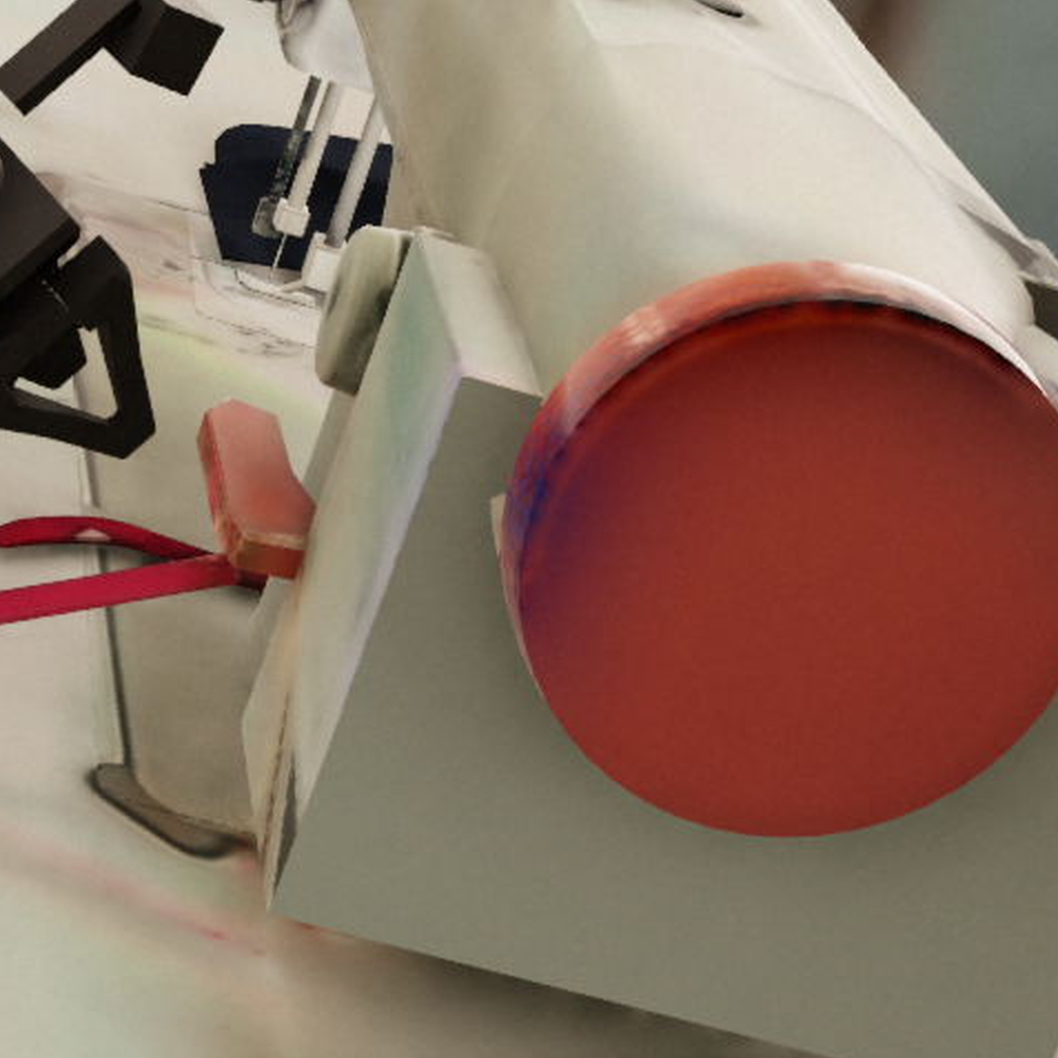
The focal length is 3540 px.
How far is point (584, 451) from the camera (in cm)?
78.8
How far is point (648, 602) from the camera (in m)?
0.80
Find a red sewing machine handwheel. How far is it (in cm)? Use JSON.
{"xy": [784, 469], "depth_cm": 79.0}
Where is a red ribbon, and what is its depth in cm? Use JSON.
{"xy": [127, 537], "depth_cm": 114.6}
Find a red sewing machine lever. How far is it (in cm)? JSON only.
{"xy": [271, 531], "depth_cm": 96.0}
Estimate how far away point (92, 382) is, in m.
1.28
